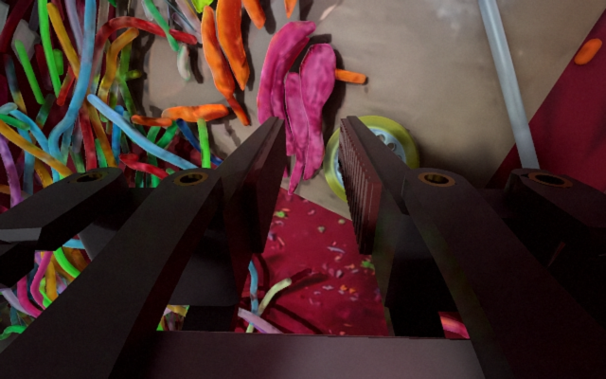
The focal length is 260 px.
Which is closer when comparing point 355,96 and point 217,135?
point 355,96

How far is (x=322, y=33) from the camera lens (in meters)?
0.175

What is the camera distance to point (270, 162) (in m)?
0.079

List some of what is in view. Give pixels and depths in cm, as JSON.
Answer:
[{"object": "orange strip", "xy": [213, 55], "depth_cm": 18.1}, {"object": "purple strand", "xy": [14, 180], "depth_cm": 20.8}, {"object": "light blue strand", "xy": [21, 116], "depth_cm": 20.7}, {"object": "bright green strand", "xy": [72, 269], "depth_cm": 22.5}, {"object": "broad pink strip", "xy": [321, 81], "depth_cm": 16.4}]

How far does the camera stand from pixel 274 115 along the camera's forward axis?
18.2cm

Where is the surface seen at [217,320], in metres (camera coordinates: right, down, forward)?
(-0.018, 0.027, 0.053)

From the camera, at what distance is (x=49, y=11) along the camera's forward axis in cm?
18.2

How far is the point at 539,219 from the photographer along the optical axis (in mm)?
40

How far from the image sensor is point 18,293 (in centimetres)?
22.8

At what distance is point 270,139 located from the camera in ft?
0.294

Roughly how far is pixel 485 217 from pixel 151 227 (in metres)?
0.045

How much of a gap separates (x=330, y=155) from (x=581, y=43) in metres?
0.154

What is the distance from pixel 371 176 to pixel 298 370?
4.6 centimetres

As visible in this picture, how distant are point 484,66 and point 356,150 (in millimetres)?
137

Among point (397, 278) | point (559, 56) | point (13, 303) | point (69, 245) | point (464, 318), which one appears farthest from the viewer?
point (13, 303)

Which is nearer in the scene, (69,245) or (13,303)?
(69,245)

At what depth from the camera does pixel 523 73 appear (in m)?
0.152

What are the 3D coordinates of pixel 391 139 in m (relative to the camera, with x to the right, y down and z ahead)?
(0.060, -0.034, 0.174)
